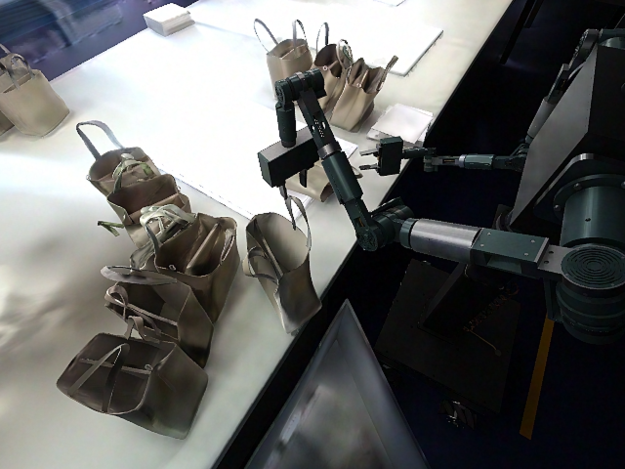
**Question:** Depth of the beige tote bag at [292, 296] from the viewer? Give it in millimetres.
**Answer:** 970 mm.

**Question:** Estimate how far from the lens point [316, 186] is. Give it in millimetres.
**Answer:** 1295 mm.

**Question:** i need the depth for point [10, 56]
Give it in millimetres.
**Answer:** 1422 mm.

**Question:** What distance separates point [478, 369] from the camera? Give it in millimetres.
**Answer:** 1446 mm.

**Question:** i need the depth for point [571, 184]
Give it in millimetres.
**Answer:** 558 mm.

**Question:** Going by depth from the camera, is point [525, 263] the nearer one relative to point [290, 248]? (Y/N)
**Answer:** Y.

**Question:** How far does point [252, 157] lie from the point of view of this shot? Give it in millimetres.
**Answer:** 1523 mm.

